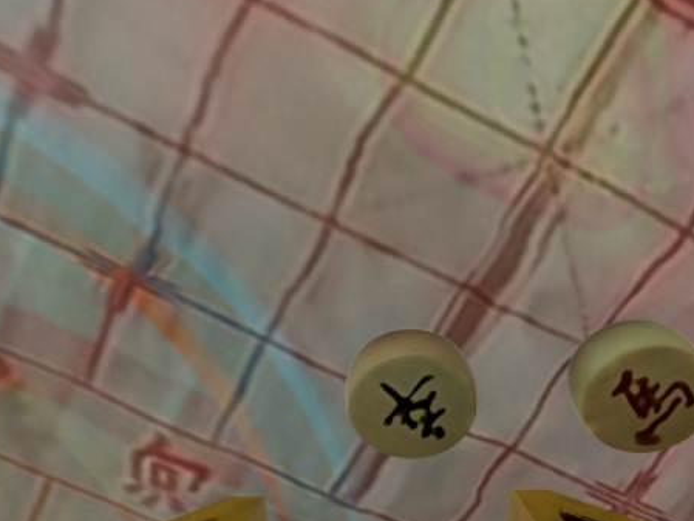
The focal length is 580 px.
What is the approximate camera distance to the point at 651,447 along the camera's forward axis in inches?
4.62

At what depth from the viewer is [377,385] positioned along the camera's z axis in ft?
0.374

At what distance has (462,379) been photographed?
113 millimetres

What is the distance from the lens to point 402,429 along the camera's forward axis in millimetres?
118

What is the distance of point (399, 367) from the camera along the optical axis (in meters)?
0.112

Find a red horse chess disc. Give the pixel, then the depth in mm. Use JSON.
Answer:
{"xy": [656, 374], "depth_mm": 110}
